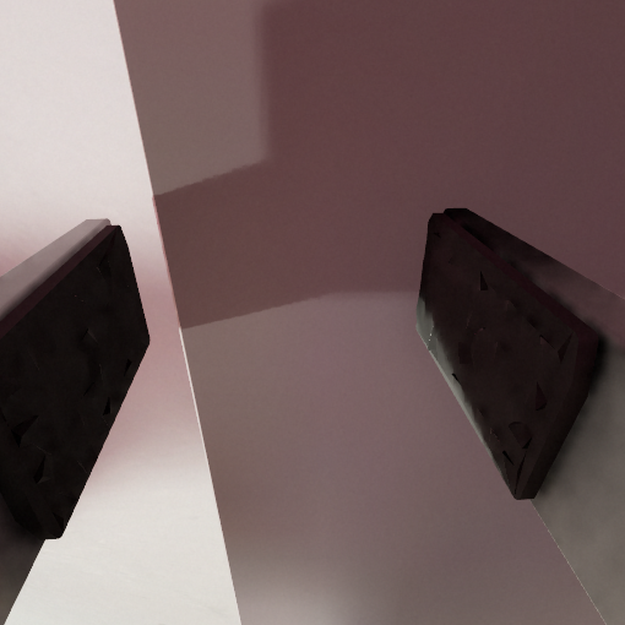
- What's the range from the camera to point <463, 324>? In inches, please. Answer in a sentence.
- From the viewpoint of this photo, point <463, 324> is 2.5 in away.
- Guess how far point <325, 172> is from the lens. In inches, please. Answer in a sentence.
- Relative to the camera, point <325, 172> sits at a depth of 2.8 in.
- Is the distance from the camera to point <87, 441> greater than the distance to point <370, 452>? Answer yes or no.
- no
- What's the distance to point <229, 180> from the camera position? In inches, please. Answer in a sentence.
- The distance from the camera to point <229, 180> is 2.8 in.
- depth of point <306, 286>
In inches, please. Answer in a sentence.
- The camera sees point <306, 286> at a depth of 3.2 in.
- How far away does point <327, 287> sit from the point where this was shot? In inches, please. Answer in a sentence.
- Relative to the camera, point <327, 287> sits at a depth of 3.2 in.
